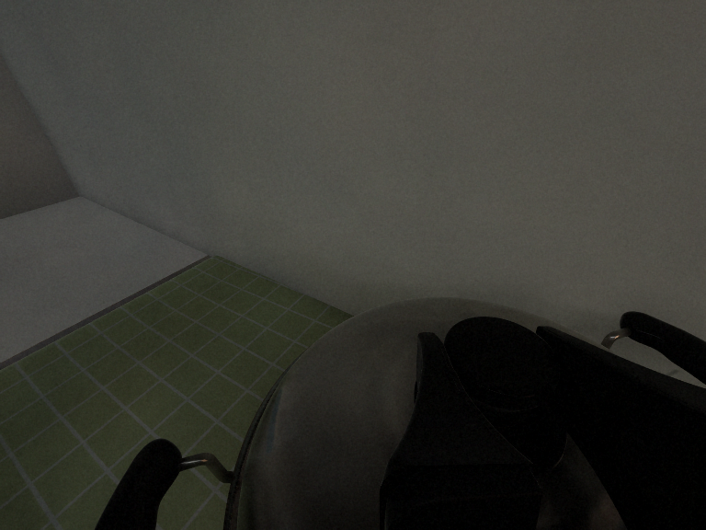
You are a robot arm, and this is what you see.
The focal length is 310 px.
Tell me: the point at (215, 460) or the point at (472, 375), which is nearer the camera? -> point at (472, 375)
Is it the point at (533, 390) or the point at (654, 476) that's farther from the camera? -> point at (533, 390)
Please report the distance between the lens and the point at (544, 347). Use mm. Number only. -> 104
